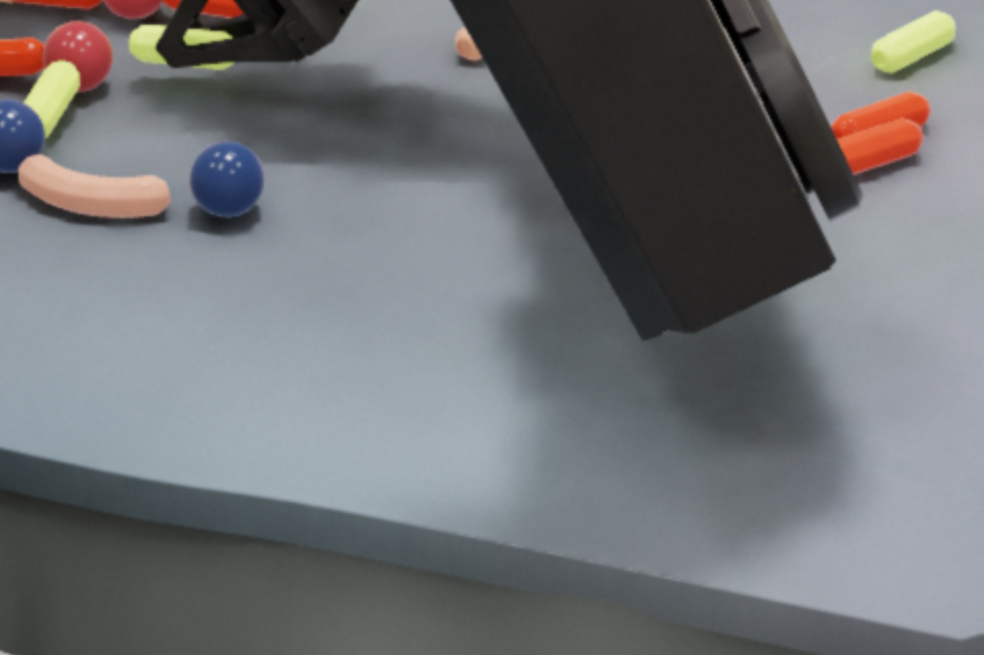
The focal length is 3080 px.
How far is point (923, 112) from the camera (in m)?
1.490
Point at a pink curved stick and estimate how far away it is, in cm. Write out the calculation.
Location: (56, 186)
Edges: (18, 176), (168, 204)
Apparent size = sqrt((168 - 18)^2 + (204 - 176)^2) = 153 px
Physical size ≈ 7.6 cm
Distance = focal length * physical size / apparent size = 3080 * 7.6 / 153 = 153.0 cm
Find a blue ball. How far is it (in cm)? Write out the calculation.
Location: (215, 169)
Edges: (189, 179), (265, 179)
Apparent size = 265 - 189 = 76 px
Physical size ≈ 3.5 cm
Distance = focal length * physical size / apparent size = 3080 * 3.5 / 76 = 141.8 cm
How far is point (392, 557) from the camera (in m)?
1.244
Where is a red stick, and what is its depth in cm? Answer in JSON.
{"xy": [857, 153], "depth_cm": 145.3}
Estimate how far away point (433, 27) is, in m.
1.610
